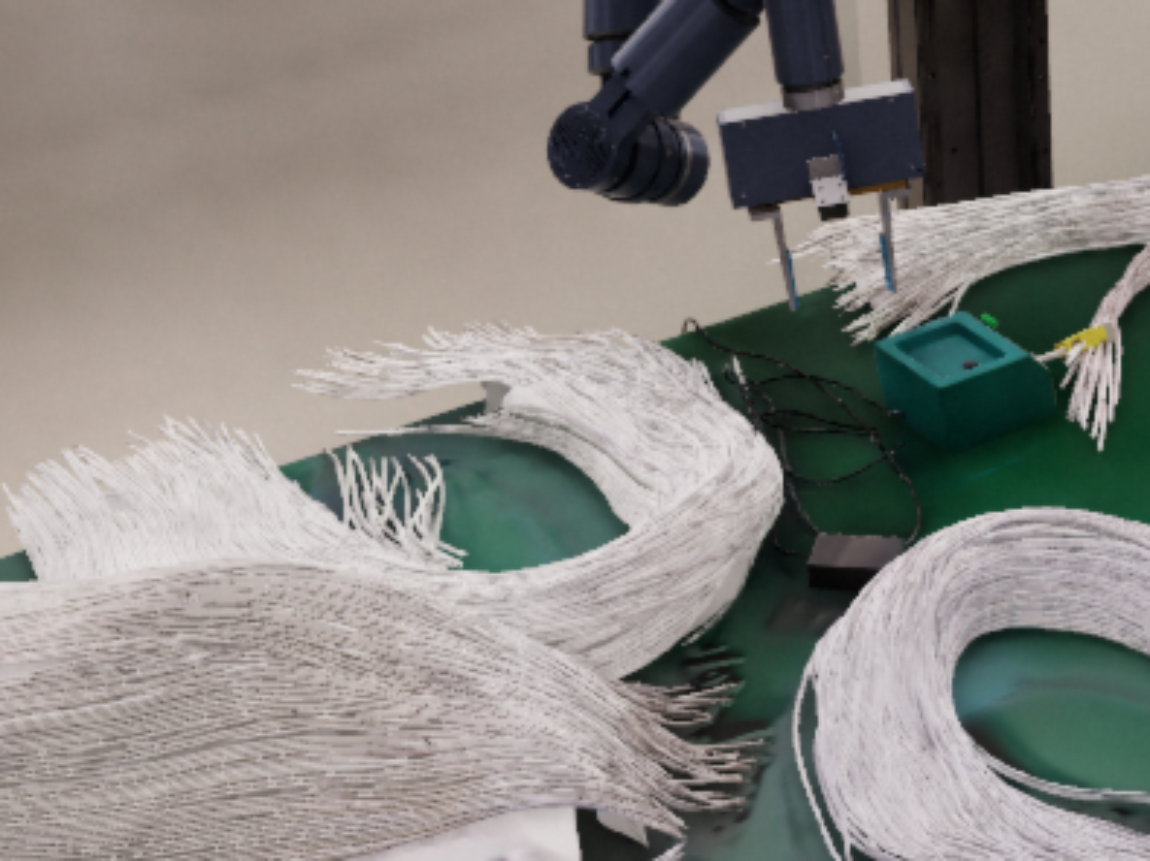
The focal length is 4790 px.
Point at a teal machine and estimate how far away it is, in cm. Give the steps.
Position in the image: (982, 402)
Opposite edges: (981, 315), (1021, 428)
Span in the image = sqrt((1021 - 981)**2 + (428 - 315)**2) = 120 px
Real span ~ 10.6 cm
Distance from the camera = focal length * real span / span in the image = 4790 * 10.6 / 120 = 423.1 cm
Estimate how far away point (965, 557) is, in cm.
374.9
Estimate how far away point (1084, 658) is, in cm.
373.7
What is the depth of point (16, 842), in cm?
348.9
